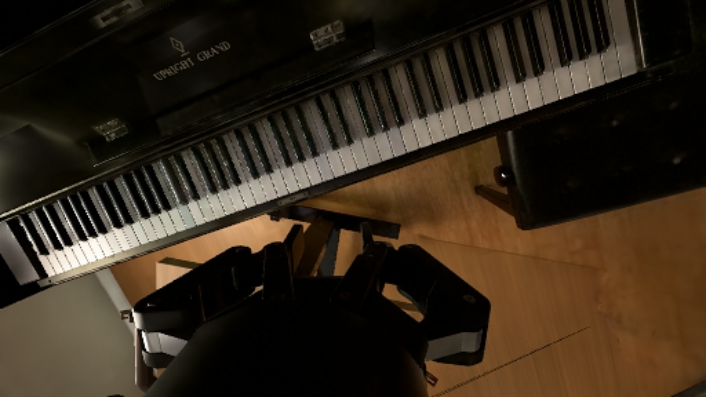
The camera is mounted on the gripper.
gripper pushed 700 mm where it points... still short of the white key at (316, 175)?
No.
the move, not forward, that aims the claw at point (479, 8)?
Right: 184 mm; up: 233 mm.
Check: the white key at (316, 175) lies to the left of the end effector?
Yes.
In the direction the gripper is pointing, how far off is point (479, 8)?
217 mm.
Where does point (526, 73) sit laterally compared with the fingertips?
Right: 294 mm.
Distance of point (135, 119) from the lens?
391 mm.
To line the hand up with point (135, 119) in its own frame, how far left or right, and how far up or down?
Left: 309 mm; up: 92 mm.
